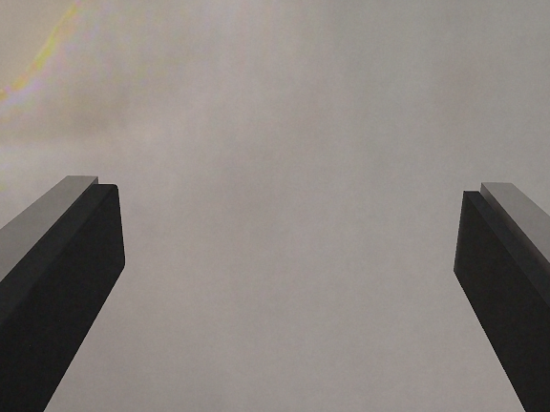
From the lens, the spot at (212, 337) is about 26.7cm away.
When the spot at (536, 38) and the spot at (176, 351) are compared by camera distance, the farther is the spot at (176, 351).
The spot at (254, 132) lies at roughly 23.5cm from the camera.
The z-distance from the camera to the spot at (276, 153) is 23.6cm.
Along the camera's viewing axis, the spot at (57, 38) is 23.5cm out.
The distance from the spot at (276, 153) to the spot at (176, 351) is 10.3cm.
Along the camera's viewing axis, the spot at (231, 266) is 25.4cm out.
